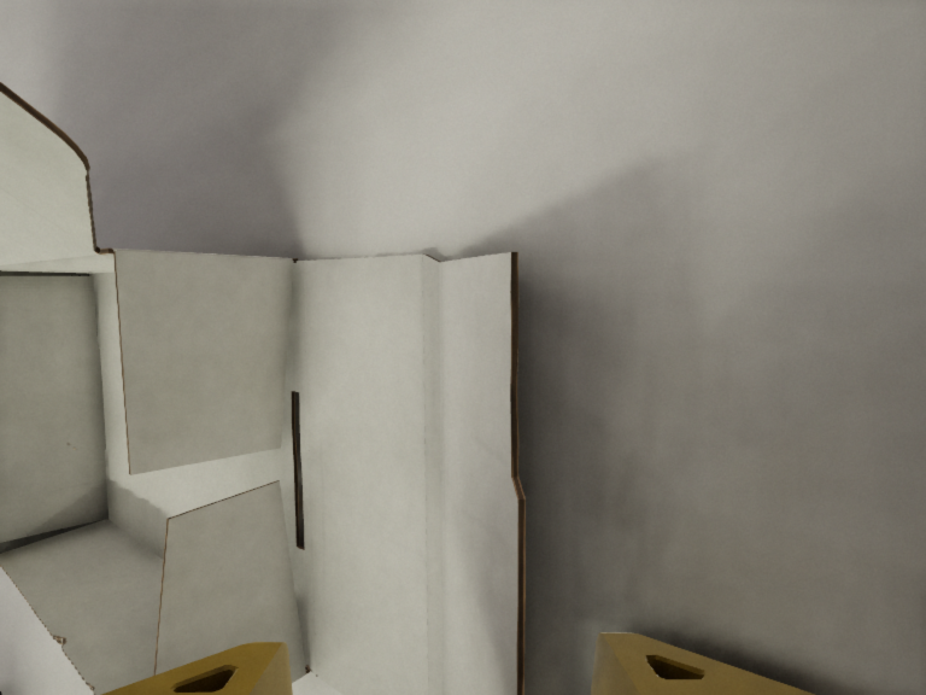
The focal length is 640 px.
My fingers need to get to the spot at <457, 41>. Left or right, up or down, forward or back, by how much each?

right by 0.003 m, then up by 0.083 m, then forward by 0.052 m

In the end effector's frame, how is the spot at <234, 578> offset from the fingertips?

left by 0.046 m, then down by 0.025 m, then forward by 0.050 m

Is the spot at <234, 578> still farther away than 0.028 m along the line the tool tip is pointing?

yes

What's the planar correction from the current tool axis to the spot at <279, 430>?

left by 0.038 m, then up by 0.002 m

